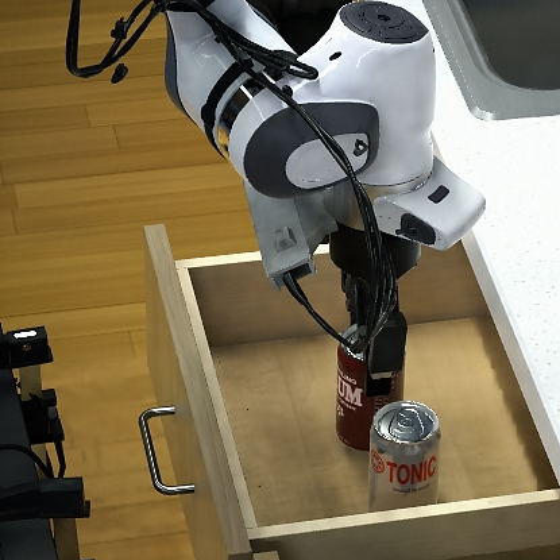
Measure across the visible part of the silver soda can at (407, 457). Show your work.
Real size ≈ 5.7 cm
Opposite edges: (369, 456), (439, 458)
Apparent size = sqrt((439 - 369)^2 + (458 - 456)^2) = 70 px
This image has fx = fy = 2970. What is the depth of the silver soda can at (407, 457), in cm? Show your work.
Distance = focal length * real size / apparent size = 2970 * 5.7 / 70 = 241.8 cm
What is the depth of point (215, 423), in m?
2.40
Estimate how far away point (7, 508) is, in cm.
232.7
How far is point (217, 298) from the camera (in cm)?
261.3
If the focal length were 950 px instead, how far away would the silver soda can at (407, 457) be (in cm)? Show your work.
Distance = focal length * real size / apparent size = 950 * 5.7 / 70 = 77.4 cm
